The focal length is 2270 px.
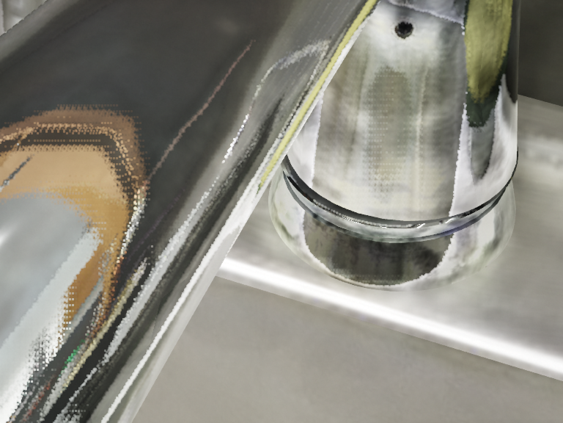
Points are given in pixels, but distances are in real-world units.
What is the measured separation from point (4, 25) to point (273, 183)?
82 millimetres

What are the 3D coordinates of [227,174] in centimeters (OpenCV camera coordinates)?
(-0.8, -0.5, 31.8)

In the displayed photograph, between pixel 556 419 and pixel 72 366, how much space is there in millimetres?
290

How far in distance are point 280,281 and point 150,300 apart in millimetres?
272

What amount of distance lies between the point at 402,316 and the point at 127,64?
0.879 feet

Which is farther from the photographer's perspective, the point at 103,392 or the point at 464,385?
the point at 464,385

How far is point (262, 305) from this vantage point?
586 mm

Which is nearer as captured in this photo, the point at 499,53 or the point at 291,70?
the point at 291,70

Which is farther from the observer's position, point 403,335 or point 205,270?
point 403,335

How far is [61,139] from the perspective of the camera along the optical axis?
30.6 cm

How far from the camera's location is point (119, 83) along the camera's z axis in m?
0.312

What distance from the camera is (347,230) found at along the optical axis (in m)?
0.575

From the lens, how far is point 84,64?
1.026 ft

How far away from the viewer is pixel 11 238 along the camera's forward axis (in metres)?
0.299

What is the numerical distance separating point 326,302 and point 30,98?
275 millimetres

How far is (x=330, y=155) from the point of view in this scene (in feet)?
1.849

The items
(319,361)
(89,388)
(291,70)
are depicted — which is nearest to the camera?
(89,388)

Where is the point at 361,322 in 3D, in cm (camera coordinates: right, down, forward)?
(2.0, 2.8, 57.7)

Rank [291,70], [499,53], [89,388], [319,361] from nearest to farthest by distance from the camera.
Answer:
[89,388], [291,70], [499,53], [319,361]

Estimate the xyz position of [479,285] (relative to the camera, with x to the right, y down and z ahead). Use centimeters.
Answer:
(5.1, 1.9, 58.1)

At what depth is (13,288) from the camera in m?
0.298

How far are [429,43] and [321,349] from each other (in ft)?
0.312

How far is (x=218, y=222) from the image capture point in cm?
31.8
